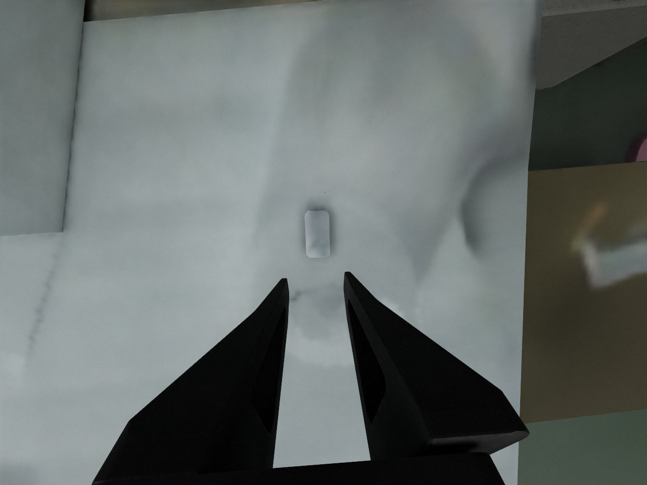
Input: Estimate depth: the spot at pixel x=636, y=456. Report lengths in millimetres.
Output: 678
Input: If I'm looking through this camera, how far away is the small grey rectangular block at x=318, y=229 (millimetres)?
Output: 152
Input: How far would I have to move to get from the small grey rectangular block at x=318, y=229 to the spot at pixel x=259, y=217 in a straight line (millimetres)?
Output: 49
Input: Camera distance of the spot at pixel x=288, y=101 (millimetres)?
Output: 144
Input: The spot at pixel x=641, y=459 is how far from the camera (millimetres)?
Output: 680
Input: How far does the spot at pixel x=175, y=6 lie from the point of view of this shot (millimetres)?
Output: 136
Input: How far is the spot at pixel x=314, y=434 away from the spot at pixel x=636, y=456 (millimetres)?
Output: 1335
